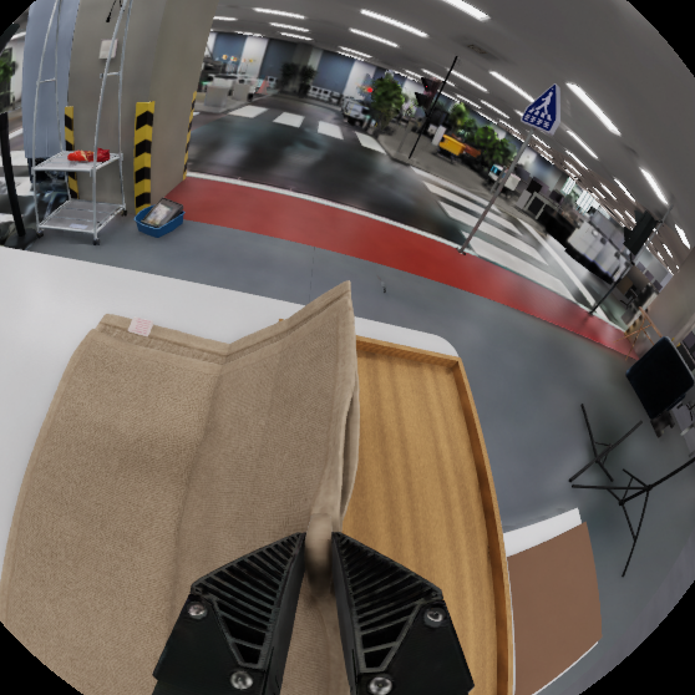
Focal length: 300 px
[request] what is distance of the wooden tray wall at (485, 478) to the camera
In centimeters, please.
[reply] 31.1 cm
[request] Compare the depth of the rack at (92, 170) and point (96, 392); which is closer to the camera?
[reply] point (96, 392)
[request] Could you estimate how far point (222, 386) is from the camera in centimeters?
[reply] 27.5 cm
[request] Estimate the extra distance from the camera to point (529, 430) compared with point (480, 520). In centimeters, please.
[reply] 128.9 cm
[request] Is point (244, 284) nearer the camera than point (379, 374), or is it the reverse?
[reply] point (379, 374)
